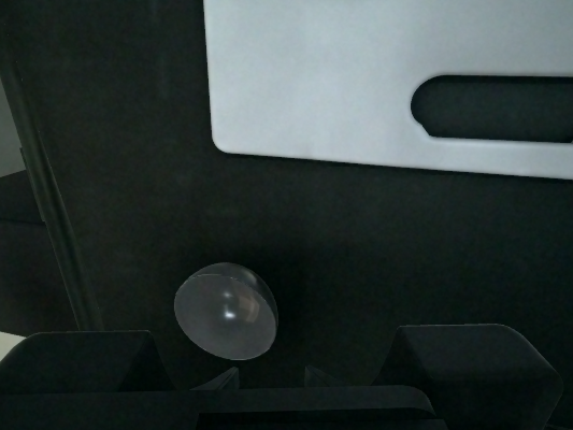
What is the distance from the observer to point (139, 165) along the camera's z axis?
0.646ft

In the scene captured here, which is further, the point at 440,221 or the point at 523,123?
the point at 440,221

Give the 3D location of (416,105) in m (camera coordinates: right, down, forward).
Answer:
(0.060, -0.051, 0.153)

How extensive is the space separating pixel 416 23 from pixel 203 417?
153 mm

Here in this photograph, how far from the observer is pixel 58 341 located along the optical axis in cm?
4.8

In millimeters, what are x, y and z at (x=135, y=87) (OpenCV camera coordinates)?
(-82, -69, 178)

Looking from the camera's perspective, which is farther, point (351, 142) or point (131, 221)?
point (131, 221)

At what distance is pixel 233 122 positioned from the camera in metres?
0.166

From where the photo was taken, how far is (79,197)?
0.711 feet

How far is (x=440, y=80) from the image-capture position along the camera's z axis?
5.78 inches

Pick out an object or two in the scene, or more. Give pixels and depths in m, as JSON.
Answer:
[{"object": "dark gray bowl", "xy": [224, 318], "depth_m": 0.219}]

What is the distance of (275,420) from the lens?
39 mm

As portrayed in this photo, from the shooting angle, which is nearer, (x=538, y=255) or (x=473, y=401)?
(x=473, y=401)

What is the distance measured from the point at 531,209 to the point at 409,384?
0.152m

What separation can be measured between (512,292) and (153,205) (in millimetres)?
214

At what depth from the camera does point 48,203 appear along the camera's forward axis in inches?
8.90

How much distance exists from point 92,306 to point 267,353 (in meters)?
0.145

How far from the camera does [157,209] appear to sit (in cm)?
20.7
